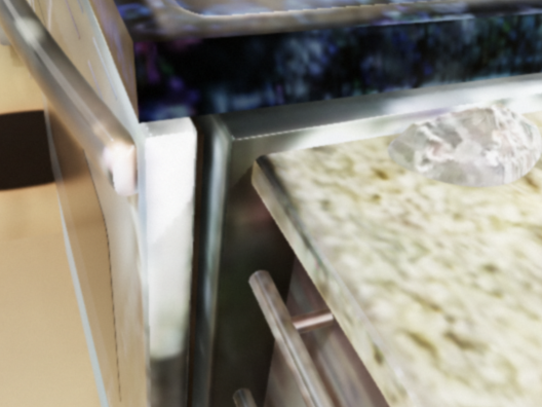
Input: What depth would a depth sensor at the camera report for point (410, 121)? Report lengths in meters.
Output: Point (410, 121) sits about 0.352 metres away.
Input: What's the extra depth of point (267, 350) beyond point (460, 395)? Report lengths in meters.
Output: My estimate is 0.213 metres.
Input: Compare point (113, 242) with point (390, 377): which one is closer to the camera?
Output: Point (390, 377) is closer to the camera.
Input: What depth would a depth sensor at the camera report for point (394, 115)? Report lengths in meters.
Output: Estimated at 0.346 metres.
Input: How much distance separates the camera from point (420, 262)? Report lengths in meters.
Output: It's about 0.281 metres away.
